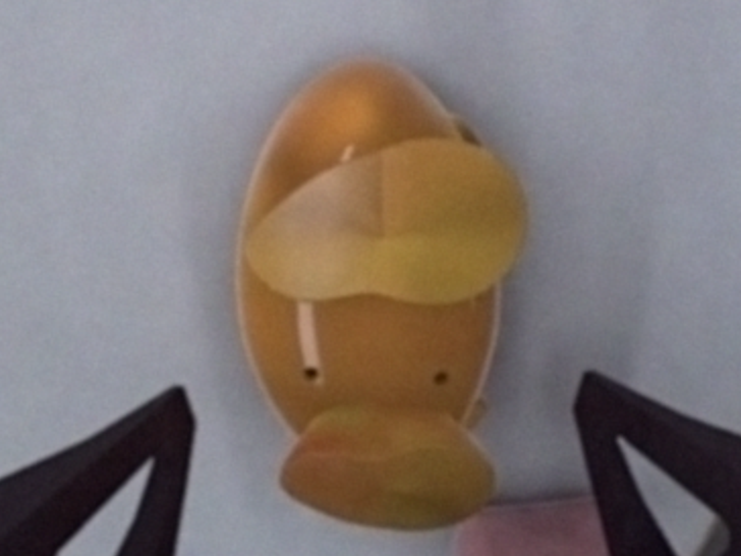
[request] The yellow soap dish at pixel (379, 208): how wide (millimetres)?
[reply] 63
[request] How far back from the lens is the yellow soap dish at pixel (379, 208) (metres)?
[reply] 0.076
